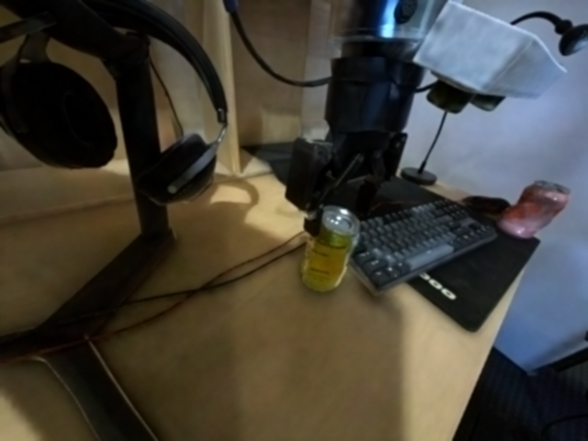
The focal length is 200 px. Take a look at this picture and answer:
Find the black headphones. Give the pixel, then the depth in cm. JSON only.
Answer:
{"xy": [77, 123], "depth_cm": 24.1}

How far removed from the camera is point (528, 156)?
74.7cm

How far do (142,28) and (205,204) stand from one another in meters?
0.295

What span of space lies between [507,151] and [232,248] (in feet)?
3.548

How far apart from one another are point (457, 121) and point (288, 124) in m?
0.737

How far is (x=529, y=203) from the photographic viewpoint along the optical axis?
0.421 m

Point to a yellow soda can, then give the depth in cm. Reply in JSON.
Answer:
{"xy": [334, 254], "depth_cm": 24.5}

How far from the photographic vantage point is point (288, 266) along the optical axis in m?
0.333

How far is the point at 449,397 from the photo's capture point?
8.31 inches

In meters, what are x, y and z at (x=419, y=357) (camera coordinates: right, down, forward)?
(0.149, 0.163, 0.239)

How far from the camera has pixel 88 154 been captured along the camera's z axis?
0.229 m

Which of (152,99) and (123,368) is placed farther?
(152,99)

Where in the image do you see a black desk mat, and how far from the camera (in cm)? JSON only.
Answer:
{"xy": [487, 269], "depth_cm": 36.6}

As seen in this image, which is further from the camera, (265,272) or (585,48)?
(585,48)

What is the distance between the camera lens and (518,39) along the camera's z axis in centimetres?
7.2

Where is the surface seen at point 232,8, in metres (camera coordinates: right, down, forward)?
(-0.043, -0.151, 0.143)

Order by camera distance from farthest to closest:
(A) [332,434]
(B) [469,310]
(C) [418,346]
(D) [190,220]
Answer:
1. (D) [190,220]
2. (B) [469,310]
3. (C) [418,346]
4. (A) [332,434]

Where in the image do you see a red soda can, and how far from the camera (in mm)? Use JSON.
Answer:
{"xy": [517, 221], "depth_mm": 446}

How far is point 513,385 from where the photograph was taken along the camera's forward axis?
903 millimetres

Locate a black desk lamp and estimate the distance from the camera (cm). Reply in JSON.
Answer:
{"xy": [579, 35], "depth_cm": 26.5}

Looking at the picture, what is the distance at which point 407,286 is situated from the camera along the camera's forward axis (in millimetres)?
324

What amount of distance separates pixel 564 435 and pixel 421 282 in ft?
3.951

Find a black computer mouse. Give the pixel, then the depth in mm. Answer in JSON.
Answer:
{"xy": [474, 204], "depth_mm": 549}
